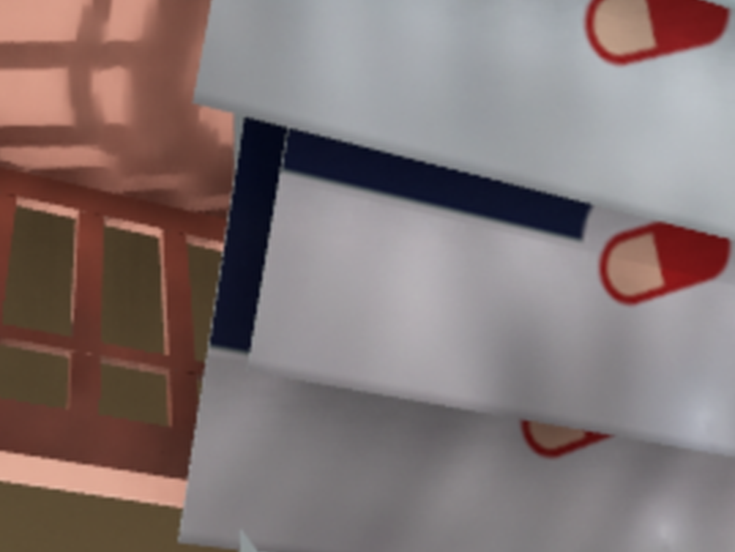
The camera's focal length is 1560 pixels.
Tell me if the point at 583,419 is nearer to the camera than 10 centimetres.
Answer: No.
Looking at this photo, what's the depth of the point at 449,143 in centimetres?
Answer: Around 13.8 centimetres.
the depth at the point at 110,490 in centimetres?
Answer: Around 15.0 centimetres.
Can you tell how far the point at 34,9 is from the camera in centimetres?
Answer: Around 17.4 centimetres.
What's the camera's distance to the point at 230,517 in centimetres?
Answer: Around 14.9 centimetres.
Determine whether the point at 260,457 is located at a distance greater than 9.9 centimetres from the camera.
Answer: Yes.
